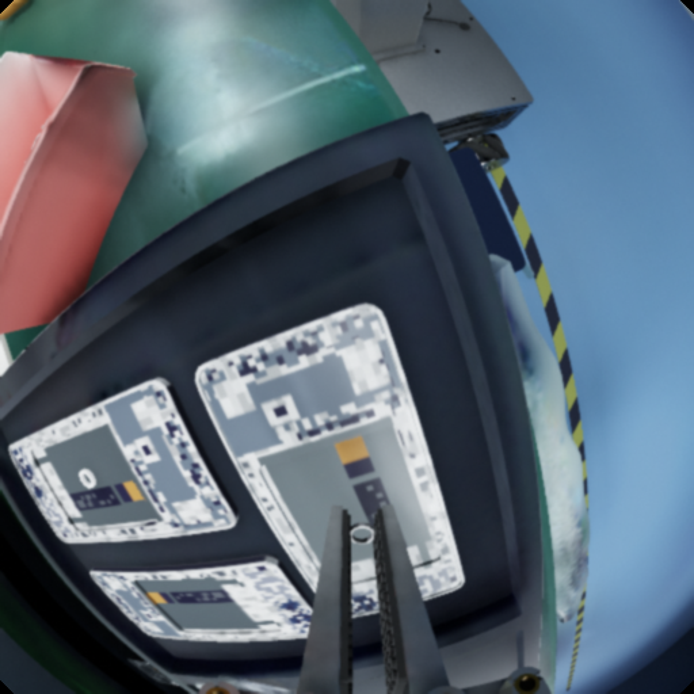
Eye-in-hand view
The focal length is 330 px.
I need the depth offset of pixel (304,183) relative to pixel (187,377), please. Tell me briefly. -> -3.2 cm.
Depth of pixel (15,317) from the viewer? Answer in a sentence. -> That's 9.9 cm.
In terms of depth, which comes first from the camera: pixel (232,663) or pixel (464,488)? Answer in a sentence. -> Pretty sure it's pixel (464,488).
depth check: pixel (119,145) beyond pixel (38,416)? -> No
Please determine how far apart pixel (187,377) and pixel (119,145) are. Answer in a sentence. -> It's about 12.0 cm.
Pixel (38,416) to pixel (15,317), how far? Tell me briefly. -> Best guess: 7.3 cm.
